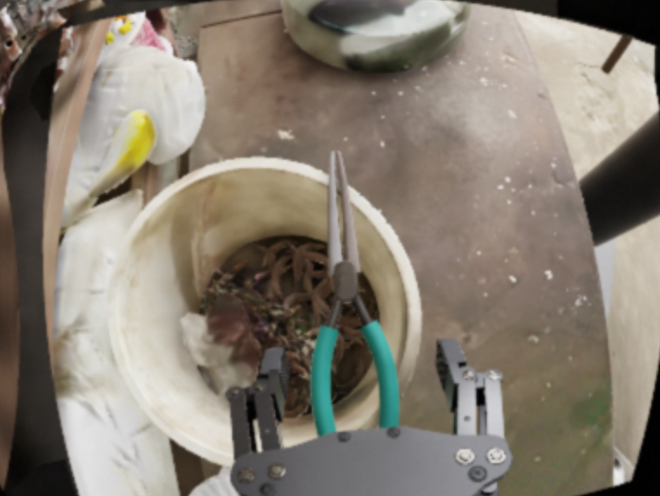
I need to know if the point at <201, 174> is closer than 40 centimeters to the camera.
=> yep
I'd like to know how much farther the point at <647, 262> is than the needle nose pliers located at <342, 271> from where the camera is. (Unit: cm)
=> 93.4
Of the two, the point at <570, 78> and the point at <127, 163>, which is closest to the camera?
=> point at <127, 163>
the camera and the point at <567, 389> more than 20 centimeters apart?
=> yep
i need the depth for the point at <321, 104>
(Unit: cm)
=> 47.8
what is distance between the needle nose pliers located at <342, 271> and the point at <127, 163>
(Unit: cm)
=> 26.4
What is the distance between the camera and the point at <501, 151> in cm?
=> 44.2
